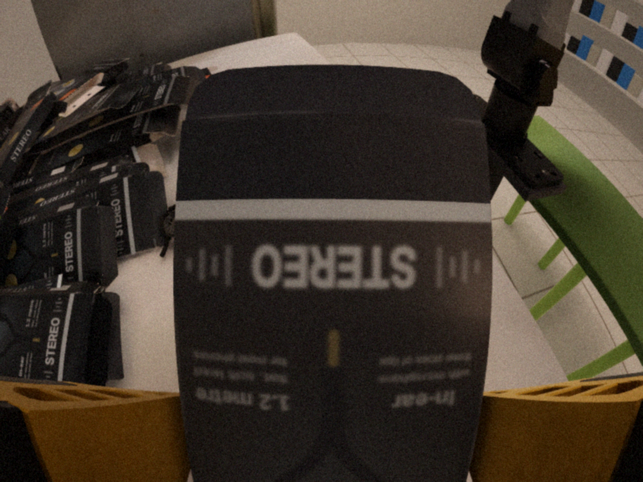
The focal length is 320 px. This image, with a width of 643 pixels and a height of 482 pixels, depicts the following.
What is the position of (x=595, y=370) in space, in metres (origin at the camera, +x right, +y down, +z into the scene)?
(0.585, 0.276, 0.477)

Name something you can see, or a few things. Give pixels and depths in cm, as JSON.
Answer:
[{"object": "flat black box", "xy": [24, 182], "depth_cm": 25.3}, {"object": "black earphone box", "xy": [378, 202], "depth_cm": 6.6}]

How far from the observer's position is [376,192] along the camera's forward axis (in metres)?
0.066

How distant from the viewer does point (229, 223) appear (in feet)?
0.218

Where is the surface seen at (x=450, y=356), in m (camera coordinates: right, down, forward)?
(0.028, 0.025, 0.064)

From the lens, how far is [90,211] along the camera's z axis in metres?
0.228

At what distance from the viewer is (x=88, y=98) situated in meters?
0.314

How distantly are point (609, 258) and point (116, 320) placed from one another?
752 mm

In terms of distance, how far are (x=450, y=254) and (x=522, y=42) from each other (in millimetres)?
321

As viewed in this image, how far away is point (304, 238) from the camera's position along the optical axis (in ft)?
0.216

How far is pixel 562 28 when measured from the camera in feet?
0.717

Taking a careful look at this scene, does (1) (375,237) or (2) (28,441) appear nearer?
(2) (28,441)

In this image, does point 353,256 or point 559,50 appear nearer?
point 353,256

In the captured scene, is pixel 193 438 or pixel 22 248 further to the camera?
pixel 22 248

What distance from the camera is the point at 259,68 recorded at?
0.225 feet

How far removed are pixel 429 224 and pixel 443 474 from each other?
6.2 centimetres

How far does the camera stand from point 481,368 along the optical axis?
0.064 metres
